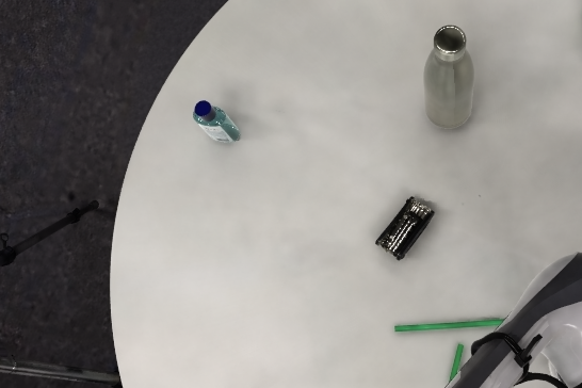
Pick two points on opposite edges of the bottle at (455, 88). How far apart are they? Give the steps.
Actual size ≈ 6.5 cm
Endpoints: (424, 88), (473, 88)
Apparent size = 473 - 424 = 49 px
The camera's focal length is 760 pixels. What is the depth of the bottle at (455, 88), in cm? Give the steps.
Distance = focal length · actual size / apparent size = 760 · 6.5 / 49 = 100.8 cm
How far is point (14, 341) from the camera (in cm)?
190.3
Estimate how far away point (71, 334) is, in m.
1.891
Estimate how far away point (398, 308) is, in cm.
109.2
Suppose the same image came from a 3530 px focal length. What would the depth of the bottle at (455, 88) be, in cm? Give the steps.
Distance = focal length · actual size / apparent size = 3530 · 6.5 / 49 = 468.3 cm
